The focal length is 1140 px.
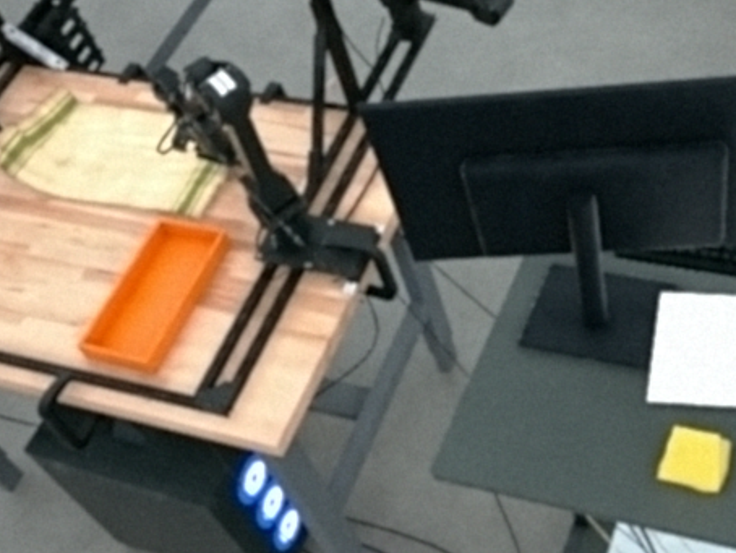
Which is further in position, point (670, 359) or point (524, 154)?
point (670, 359)

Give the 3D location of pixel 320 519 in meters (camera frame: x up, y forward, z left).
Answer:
(-0.509, 2.391, 0.097)

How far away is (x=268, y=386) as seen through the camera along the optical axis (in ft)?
6.744

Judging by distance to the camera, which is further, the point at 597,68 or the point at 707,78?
the point at 597,68

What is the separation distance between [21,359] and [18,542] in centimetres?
96.9

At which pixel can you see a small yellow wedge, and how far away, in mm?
(697, 462), 1550 mm

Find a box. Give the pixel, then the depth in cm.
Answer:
(162, 307), 222.5 cm

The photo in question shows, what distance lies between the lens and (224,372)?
210.0 cm

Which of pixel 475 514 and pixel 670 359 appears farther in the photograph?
pixel 475 514

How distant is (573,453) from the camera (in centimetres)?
166.8

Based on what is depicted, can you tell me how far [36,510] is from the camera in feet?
9.989

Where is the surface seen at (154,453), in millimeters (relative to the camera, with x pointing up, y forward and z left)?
(-370, 2442, 439)

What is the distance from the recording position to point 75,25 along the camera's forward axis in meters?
2.894

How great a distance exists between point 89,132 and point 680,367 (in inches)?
57.58

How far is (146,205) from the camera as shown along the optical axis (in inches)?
94.62

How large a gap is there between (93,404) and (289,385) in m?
0.374

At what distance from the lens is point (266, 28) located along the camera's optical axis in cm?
403.2

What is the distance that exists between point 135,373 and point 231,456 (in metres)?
0.339

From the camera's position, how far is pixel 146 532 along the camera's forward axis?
2697 mm
